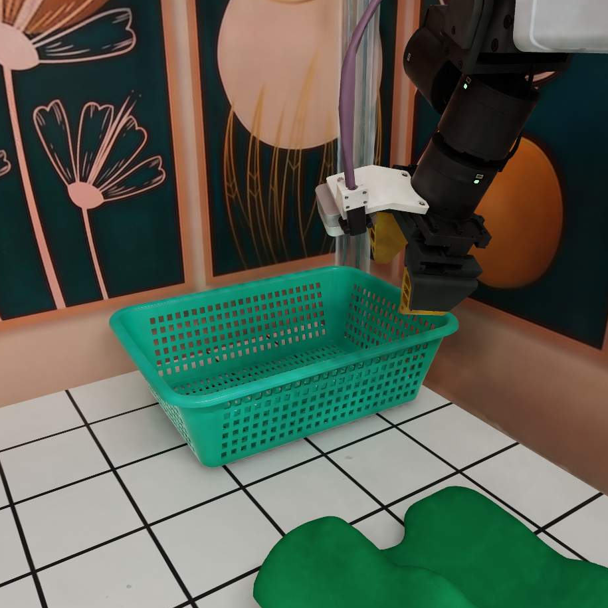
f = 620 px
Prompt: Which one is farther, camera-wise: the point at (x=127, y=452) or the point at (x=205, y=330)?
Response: the point at (x=205, y=330)

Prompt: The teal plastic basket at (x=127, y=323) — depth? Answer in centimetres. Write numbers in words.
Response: seventy-five centimetres

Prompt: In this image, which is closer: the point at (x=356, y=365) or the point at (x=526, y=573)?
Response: the point at (x=526, y=573)

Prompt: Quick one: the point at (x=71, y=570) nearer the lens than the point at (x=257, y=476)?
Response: yes

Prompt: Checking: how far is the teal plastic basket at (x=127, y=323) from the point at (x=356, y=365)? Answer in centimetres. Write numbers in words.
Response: twenty-nine centimetres

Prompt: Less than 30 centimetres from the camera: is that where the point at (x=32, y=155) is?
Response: no

